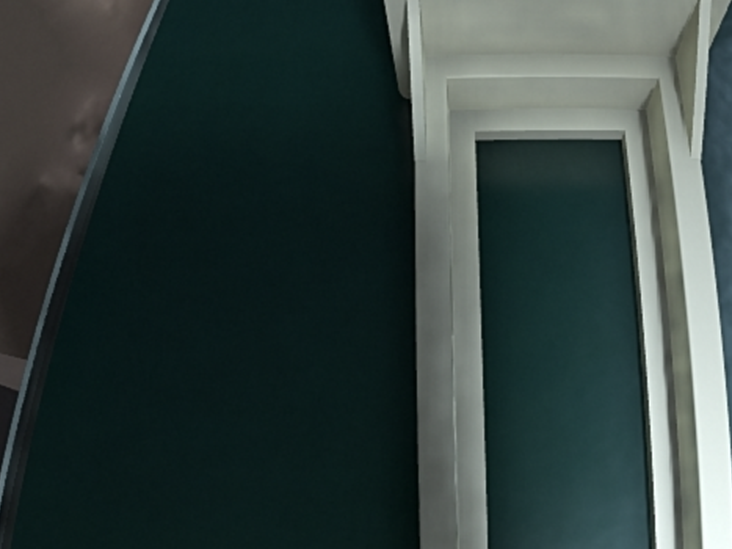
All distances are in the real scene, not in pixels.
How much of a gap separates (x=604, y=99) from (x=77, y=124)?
443 mm

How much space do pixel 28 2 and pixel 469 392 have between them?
55.9 cm

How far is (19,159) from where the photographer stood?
519 millimetres

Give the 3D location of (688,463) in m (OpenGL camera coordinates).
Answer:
(0.055, -0.031, -0.127)

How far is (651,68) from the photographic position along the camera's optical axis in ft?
0.476

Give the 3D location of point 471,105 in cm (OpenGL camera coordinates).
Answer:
(2.0, 3.4, -15.9)

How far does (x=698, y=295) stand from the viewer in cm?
13.0

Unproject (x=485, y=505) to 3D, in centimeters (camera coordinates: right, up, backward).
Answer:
(2.0, -4.0, -13.6)

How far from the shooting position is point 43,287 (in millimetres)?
483

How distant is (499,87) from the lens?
0.498ft

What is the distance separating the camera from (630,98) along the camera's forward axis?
15.2cm

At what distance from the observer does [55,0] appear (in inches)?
22.17

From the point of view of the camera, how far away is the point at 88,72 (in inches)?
21.00

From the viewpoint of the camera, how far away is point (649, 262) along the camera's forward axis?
0.478 ft
